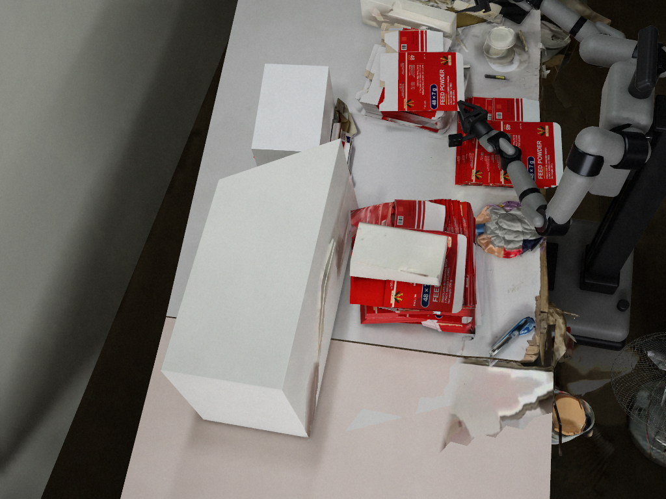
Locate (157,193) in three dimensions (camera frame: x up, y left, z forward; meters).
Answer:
(0.242, 0.762, 3.425)

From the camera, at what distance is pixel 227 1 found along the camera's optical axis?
375.3 centimetres

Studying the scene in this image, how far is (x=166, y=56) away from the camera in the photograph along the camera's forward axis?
3232 mm

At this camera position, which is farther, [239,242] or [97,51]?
[97,51]

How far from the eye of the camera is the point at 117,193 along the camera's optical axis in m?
3.06

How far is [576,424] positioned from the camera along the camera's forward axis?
7.557 feet

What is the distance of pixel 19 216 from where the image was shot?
2451 millimetres

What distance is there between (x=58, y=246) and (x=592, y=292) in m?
1.94

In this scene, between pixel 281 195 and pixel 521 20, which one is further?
pixel 521 20

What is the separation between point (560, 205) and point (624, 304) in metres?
1.01

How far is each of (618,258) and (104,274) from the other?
1923 mm

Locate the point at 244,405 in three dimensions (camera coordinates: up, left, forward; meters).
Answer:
(-0.395, 0.224, 2.001)

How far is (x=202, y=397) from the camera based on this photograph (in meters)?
2.01

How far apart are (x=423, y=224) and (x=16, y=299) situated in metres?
1.33

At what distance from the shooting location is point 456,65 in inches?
99.46

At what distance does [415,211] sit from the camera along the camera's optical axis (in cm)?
221.3
